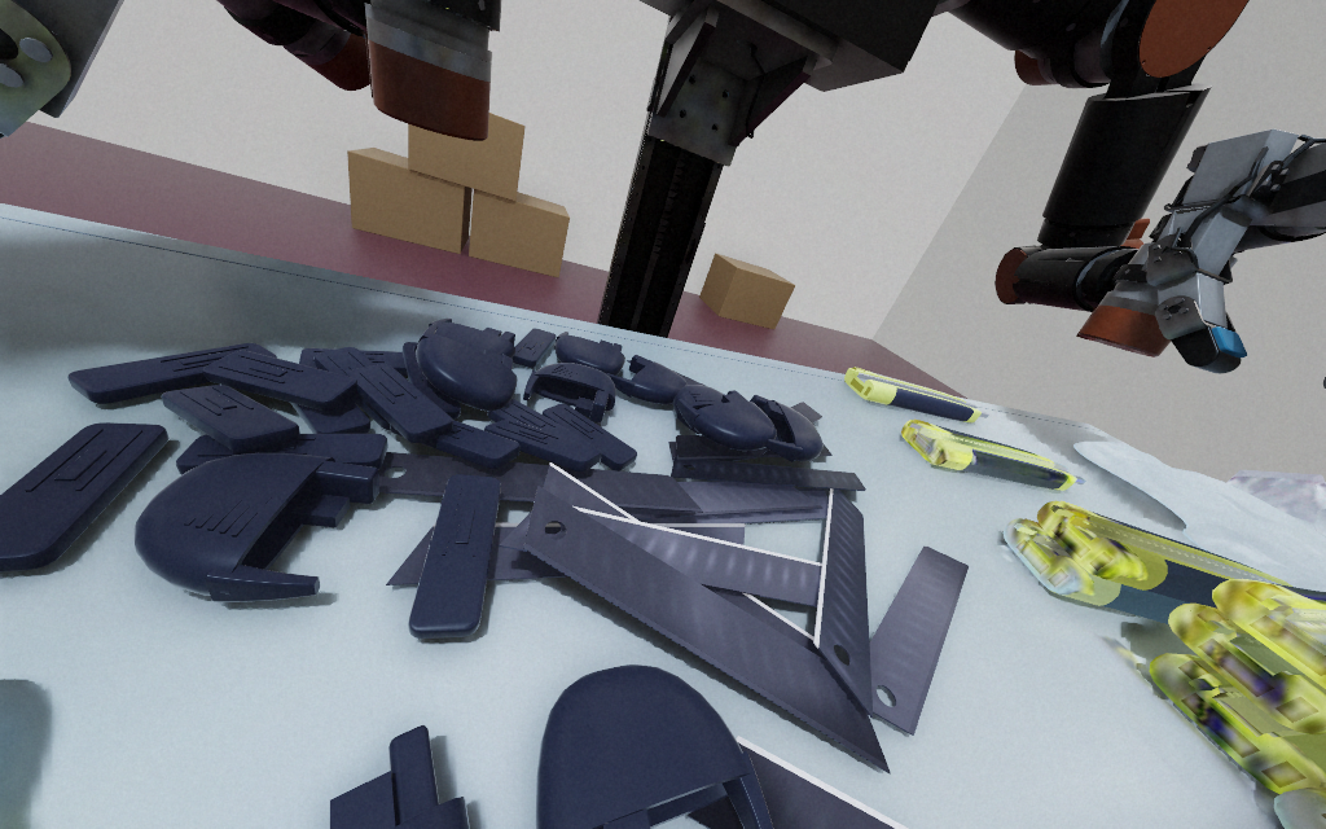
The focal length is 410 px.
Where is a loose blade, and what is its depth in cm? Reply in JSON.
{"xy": [834, 599], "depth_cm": 12.2}
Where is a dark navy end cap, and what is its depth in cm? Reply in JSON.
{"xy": [228, 531], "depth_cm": 8.1}
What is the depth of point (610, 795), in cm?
6.5
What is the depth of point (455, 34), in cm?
23.9
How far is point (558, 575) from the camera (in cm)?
10.7
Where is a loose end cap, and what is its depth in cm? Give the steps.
Pixel: (617, 742)
Edges: (540, 746), (740, 746)
Size in pixels = 740 - 540 = 200 px
True size ≈ 3.7 cm
Depth = focal length * true size / size in pixels = 410 * 3.7 / 200 = 7.6 cm
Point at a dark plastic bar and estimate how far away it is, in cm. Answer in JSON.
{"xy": [159, 372], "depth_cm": 11.8}
